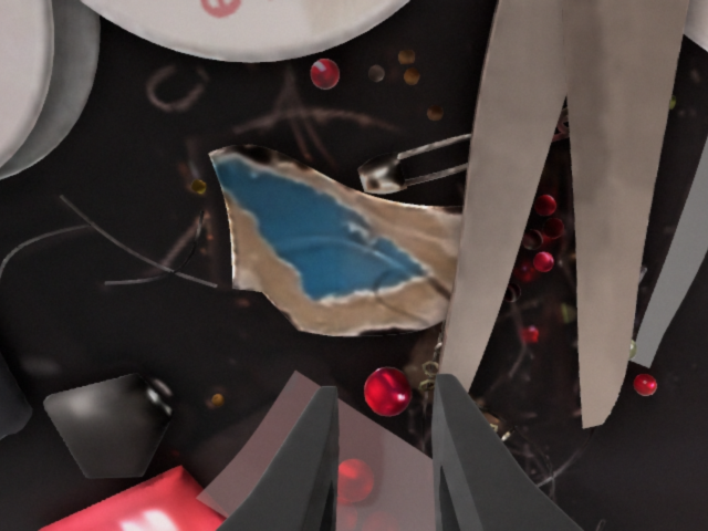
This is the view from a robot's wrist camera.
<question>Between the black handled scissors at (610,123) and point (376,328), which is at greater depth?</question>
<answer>Point (376,328).</answer>
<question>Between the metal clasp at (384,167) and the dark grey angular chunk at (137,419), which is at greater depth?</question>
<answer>The dark grey angular chunk.</answer>
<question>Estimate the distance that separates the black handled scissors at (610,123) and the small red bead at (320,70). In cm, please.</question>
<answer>4.3 cm.</answer>
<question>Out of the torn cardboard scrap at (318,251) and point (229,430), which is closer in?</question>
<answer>The torn cardboard scrap at (318,251).</answer>
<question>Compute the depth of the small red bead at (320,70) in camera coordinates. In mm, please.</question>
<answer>95 mm.</answer>
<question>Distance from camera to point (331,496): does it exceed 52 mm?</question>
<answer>Yes.</answer>
